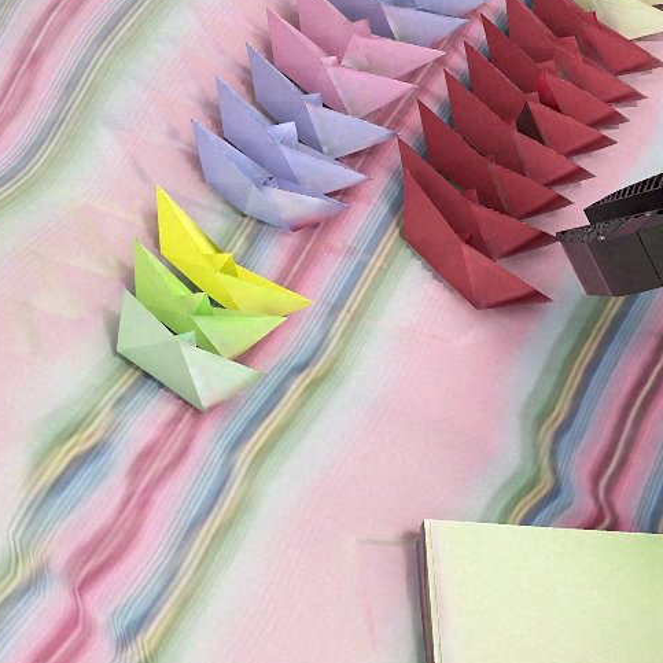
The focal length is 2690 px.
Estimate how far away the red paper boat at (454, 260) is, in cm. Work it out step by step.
Physical size ~ 2.2 cm
Edge pixels: (442, 275), (473, 240)
Size in pixels = sqrt((473 - 442)**2 + (275 - 240)**2) = 47 px
Distance = focal length * physical size / size in pixels = 2690 * 2.2 / 47 = 125.9 cm
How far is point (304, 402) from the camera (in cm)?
119.8
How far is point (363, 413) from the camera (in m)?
1.203
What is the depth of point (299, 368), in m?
1.214
